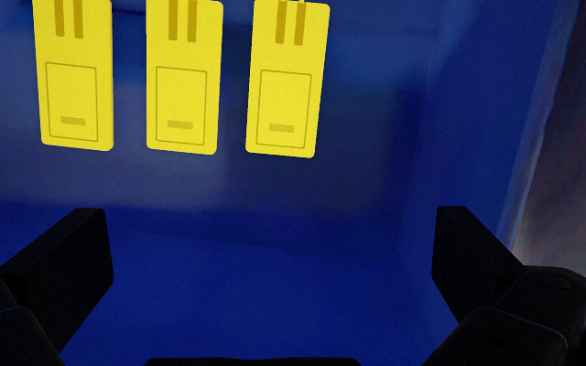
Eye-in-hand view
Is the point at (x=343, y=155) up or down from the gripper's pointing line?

In the gripper frame, pointing straight at the point at (x=343, y=155) requires the gripper to move down.

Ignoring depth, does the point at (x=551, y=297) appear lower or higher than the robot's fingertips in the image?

The point at (x=551, y=297) is lower in the image.

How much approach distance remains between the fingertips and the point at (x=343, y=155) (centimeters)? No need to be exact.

Along where the gripper points, the separation between its tips and the point at (x=343, y=155) is 34 centimetres.

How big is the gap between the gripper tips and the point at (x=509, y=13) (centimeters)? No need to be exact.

The point at (x=509, y=13) is located 24 centimetres from the end effector's fingertips.

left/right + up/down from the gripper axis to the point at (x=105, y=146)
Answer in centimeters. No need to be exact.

The in-plane displacement from the gripper axis to the point at (x=105, y=146) amounts to 18 centimetres to the left and 5 centimetres down.

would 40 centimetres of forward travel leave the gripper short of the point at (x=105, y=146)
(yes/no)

No.

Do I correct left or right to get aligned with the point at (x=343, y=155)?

Relative to my fingers, the point at (x=343, y=155) is on my right.

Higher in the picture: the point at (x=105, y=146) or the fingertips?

The point at (x=105, y=146) is higher in the picture.

